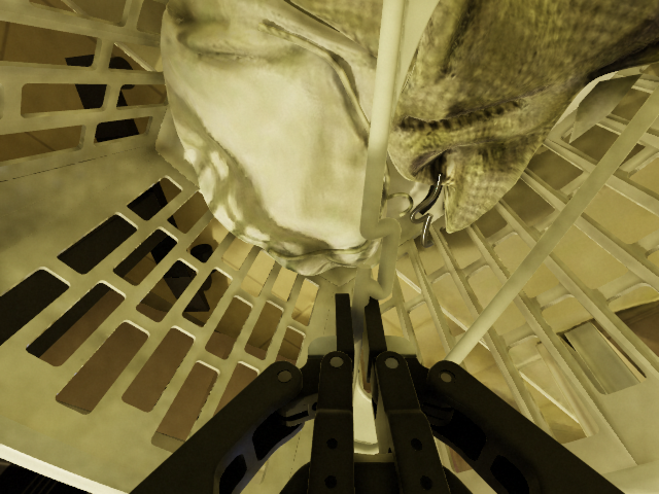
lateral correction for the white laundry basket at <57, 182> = left
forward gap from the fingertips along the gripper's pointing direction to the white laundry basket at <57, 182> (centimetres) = 11.5
